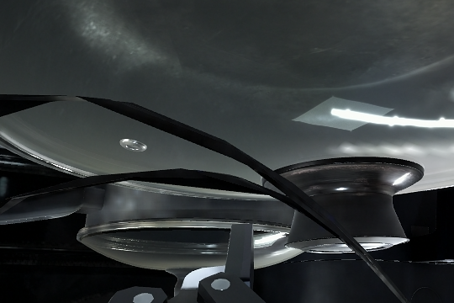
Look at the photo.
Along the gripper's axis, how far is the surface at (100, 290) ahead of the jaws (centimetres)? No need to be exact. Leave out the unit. 26
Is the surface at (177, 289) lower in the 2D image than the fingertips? yes
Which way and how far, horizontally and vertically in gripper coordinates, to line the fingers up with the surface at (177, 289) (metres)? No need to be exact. 0.10 left, then 0.12 down
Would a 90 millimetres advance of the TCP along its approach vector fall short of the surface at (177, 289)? yes
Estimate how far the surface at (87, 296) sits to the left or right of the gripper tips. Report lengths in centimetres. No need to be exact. 21 left
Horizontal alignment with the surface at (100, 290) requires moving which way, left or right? left
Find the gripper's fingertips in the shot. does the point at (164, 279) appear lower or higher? lower
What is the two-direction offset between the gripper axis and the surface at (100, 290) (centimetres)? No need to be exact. 20 left, then 19 down
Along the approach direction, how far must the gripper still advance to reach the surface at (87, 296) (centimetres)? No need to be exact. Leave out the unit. 25
